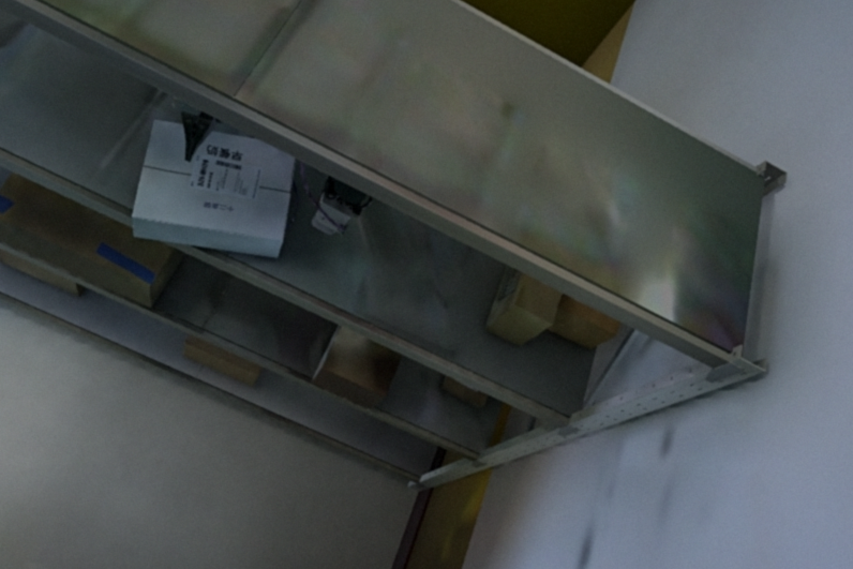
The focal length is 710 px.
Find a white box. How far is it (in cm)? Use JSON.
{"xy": [250, 198], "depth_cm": 139.1}
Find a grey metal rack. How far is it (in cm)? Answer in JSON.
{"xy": [560, 165], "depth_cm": 114.4}
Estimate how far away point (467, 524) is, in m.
2.011
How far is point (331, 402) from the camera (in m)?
2.477
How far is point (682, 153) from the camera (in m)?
1.257
